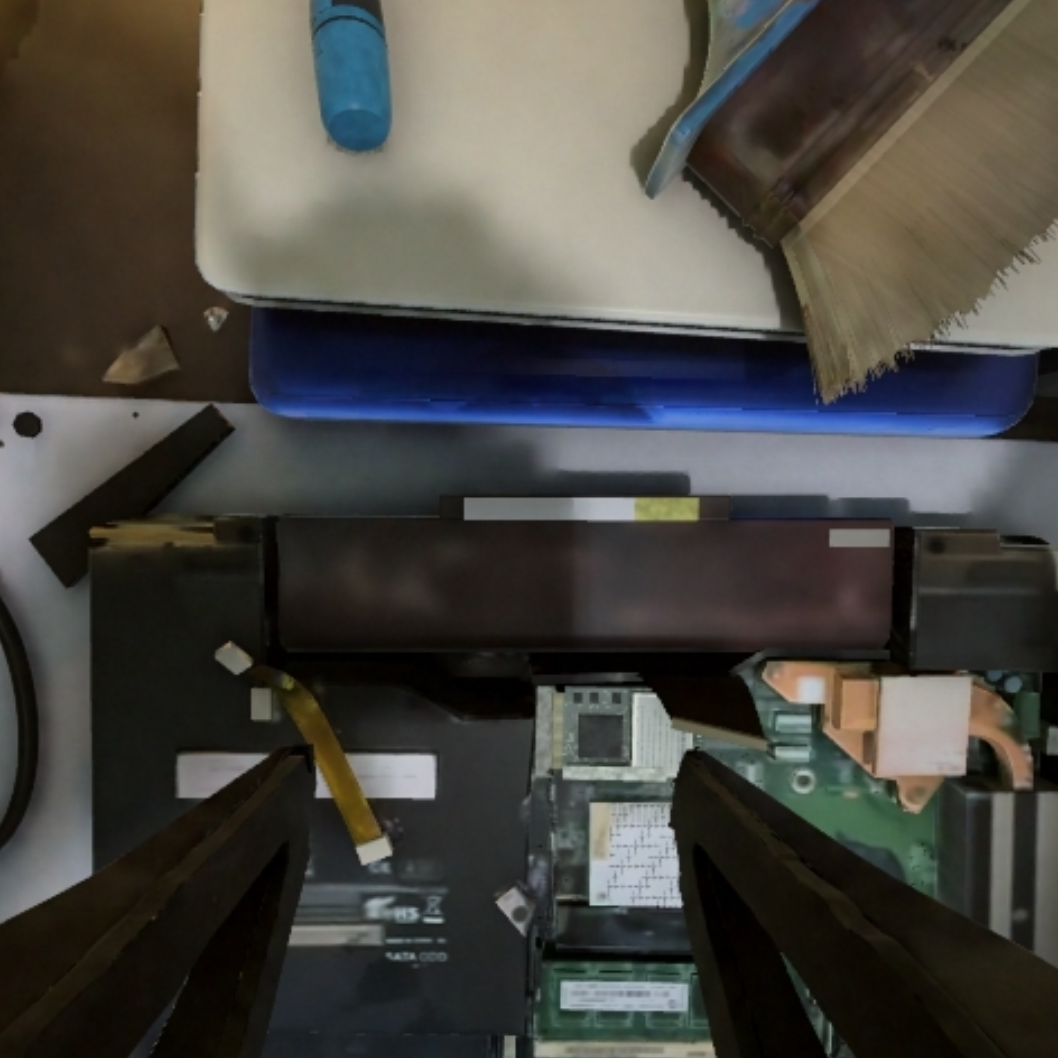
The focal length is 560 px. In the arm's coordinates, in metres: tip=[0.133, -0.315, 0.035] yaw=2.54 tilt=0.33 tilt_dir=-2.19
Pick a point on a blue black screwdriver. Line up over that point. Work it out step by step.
Blue black screwdriver: at (364, 81)
Spot straight below the gripper: (489, 647)
Offset right in the image ~ -0.032 m
Offset up in the image ~ 0.143 m
Image right, in the arm's axes = (cos(yaw), sin(yaw)) = (cos(2.54), sin(2.54)) = (-0.824, 0.566)
Image up, in the arm's axes = (-sin(yaw), cos(yaw)) = (-0.566, -0.824)
Move = offset right * image right + offset up * image up = -0.032 * (-0.824, 0.566) + 0.143 * (-0.566, -0.824) = (-0.055, -0.136) m
New position = tip + move = (0.133, -0.315) + (-0.055, -0.136) = (0.078, -0.451) m
Length of the move = sqrt((-0.055)**2 + (-0.136)**2) = 0.147 m
Lined up before moving (within 0.02 m)? 0.147 >= 0.02, so no
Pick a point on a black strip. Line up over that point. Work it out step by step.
Black strip: at (160, 474)
Spot straight below the gripper: (489, 647)
Offset right in the image ~ -0.119 m
Offset up in the image ~ 0.055 m
Image right, in the arm's axes = (cos(yaw), sin(yaw)) = (cos(2.54), sin(2.54)) = (-0.824, 0.566)
Image up, in the arm's axes = (-sin(yaw), cos(yaw)) = (-0.566, -0.824)
Move = offset right * image right + offset up * image up = -0.119 * (-0.824, 0.566) + 0.055 * (-0.566, -0.824) = (0.067, -0.113) m
New position = tip + move = (0.133, -0.315) + (0.067, -0.113) = (0.200, -0.428) m
Length of the move = sqrt(0.067**2 + (-0.113)**2) = 0.131 m
Lined up before moving (within 0.02 m)? 0.131 >= 0.02, so no
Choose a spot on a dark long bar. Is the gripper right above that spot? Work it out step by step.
Dark long bar: at (729, 568)
Spot straight below the gripper: (489, 647)
Offset right in the image ~ 0.076 m
Offset up in the image ~ 0.028 m
Image right, in the arm's axes = (cos(yaw), sin(yaw)) = (cos(2.54), sin(2.54)) = (-0.824, 0.566)
Image up, in the arm's axes = (-sin(yaw), cos(yaw)) = (-0.566, -0.824)
Move = offset right * image right + offset up * image up = 0.076 * (-0.824, 0.566) + 0.028 * (-0.566, -0.824) = (-0.078, 0.020) m
New position = tip + move = (0.133, -0.315) + (-0.078, 0.020) = (0.055, -0.295) m
Length of the move = sqrt((-0.078)**2 + 0.020**2) = 0.081 m
Lined up (within 0.02 m)? 0.081 >= 0.02, so no
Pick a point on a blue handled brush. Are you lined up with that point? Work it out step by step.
Blue handled brush: at (805, 108)
Spot straight below the gripper: (489, 647)
Offset right in the image ~ 0.069 m
Offset up in the image ~ 0.138 m
Image right, in the arm's axes = (cos(yaw), sin(yaw)) = (cos(2.54), sin(2.54)) = (-0.824, 0.566)
Image up, in the arm's axes = (-sin(yaw), cos(yaw)) = (-0.566, -0.824)
Move = offset right * image right + offset up * image up = 0.069 * (-0.824, 0.566) + 0.138 * (-0.566, -0.824) = (-0.135, -0.075) m
New position = tip + move = (0.133, -0.315) + (-0.135, -0.075) = (-0.002, -0.390) m
Length of the move = sqrt((-0.135)**2 + (-0.075)**2) = 0.154 m
Lined up (within 0.02 m)? 0.154 >= 0.02, so no
